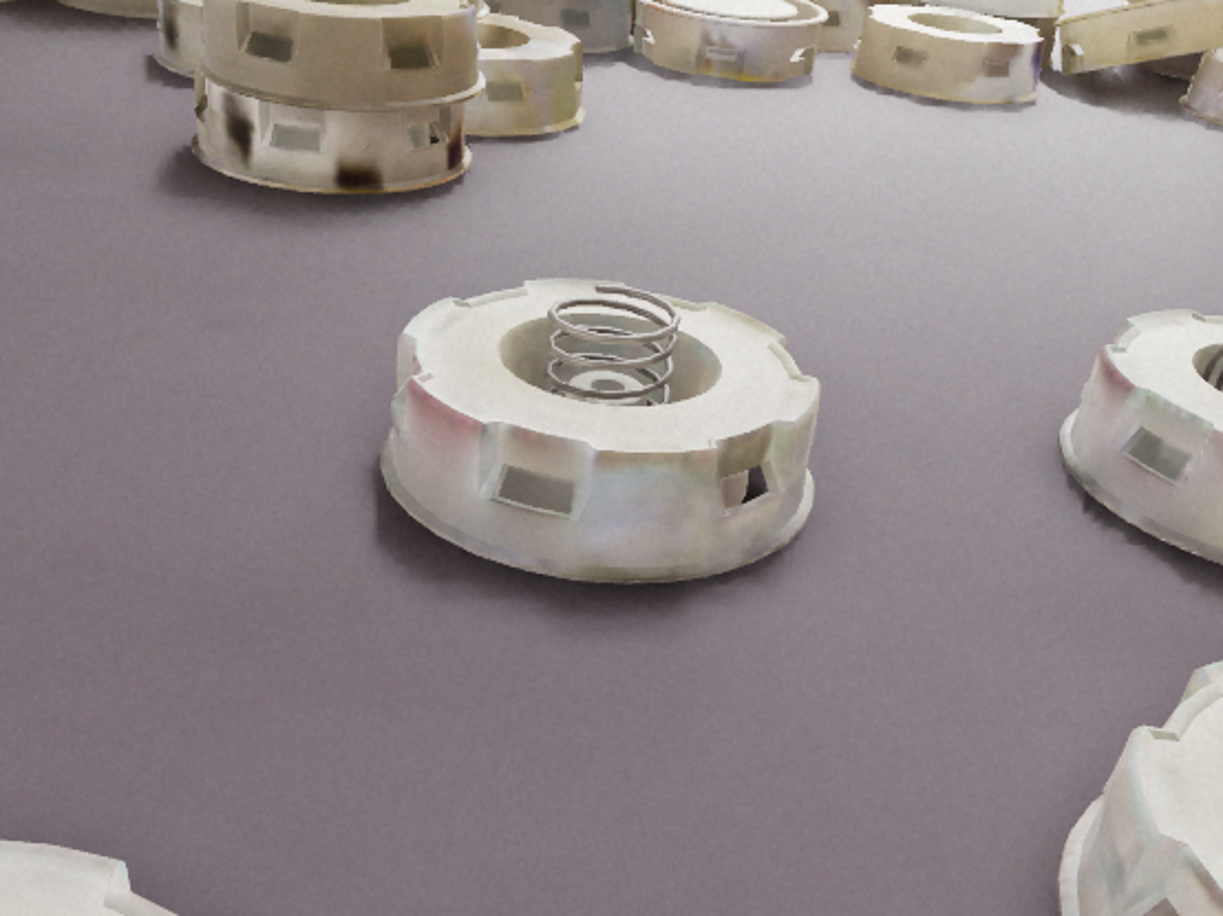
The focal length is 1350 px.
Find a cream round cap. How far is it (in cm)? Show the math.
Position in the image: (996, 71)
Edge pixels: (858, 39), (1041, 69)
Size in the image = √((1041 - 858)² + (69 - 39)²) = 185 px
Physical size ≈ 6.2 cm
Distance from the camera = focal length × physical size / size in the image = 1350 × 6.2 / 185 = 45.2 cm
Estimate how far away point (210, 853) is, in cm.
13.2
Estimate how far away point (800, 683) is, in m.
0.17
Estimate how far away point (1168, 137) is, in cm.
43.0
